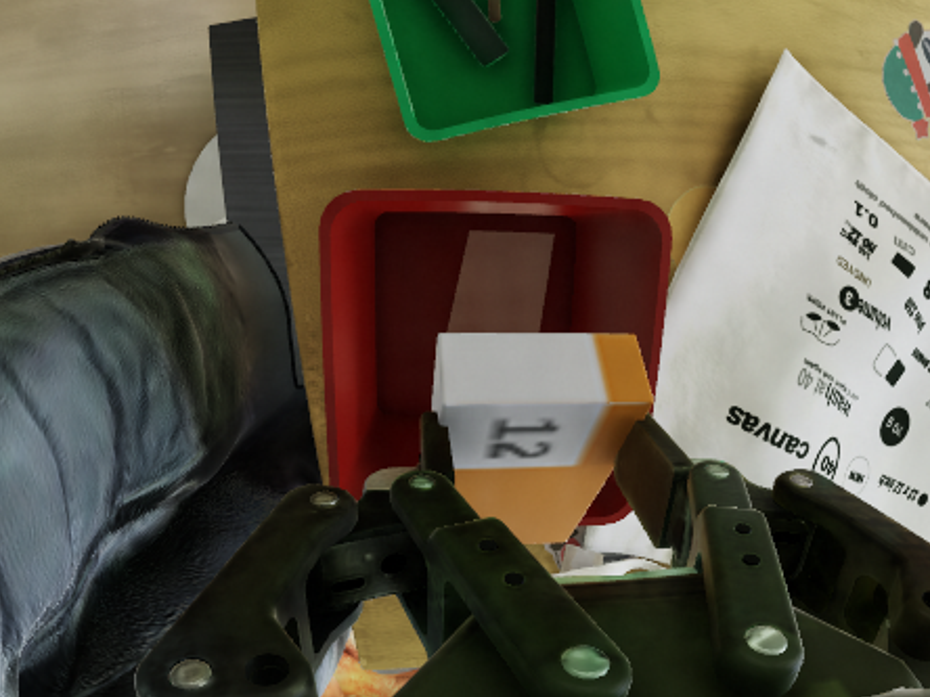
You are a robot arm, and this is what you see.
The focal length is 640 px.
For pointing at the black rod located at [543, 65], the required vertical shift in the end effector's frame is up.
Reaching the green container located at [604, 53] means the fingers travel 2.2 in right, 5.0 in up and 5.5 in forward.
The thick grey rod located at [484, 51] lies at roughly 10.5 in from the camera.
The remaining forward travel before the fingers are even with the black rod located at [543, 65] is 6.1 in.
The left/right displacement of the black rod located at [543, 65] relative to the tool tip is 1.2 in right.
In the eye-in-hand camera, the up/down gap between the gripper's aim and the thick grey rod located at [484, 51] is 5.0 in up.
